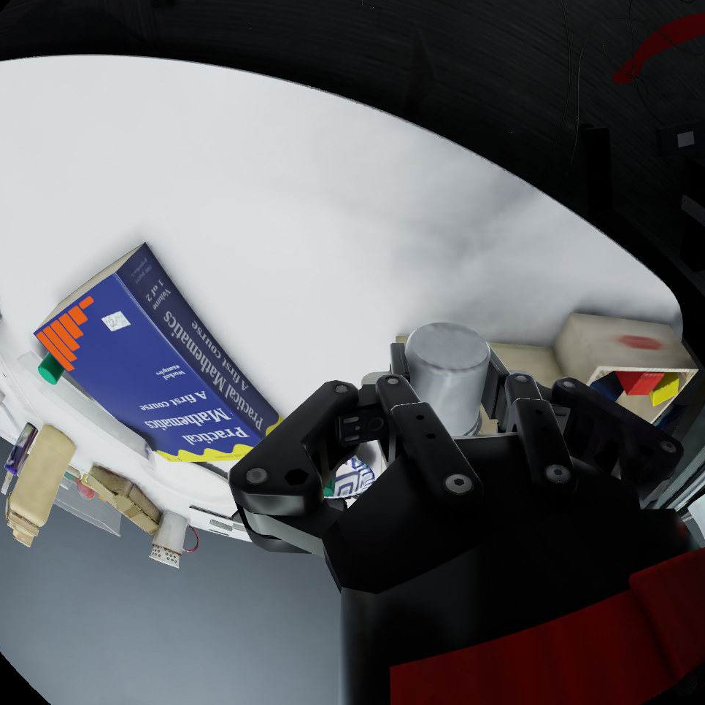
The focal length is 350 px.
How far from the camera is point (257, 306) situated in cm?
26.5

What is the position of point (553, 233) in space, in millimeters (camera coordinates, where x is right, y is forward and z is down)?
(134, 195, -80)

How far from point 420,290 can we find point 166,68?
0.758ft

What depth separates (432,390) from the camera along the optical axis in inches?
5.43

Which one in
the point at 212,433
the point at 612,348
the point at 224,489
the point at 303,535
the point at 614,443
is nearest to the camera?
the point at 303,535

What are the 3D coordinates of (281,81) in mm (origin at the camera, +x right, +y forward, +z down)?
(-44, 147, -147)

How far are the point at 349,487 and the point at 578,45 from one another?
114.2cm

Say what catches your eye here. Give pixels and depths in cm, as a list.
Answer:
- tan water bottle (48,478): 48.2 cm
- brown package (116,490): 62.0 cm

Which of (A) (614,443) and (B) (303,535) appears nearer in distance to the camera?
(B) (303,535)

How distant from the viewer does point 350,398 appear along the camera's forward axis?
0.114 meters

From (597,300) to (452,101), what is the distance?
0.772 meters

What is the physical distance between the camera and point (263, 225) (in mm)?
215

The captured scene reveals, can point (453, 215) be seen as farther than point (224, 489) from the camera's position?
No

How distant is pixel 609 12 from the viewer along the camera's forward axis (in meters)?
0.392

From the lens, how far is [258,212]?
20.8cm

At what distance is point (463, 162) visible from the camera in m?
0.172

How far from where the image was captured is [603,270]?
208 millimetres

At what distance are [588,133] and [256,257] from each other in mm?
914
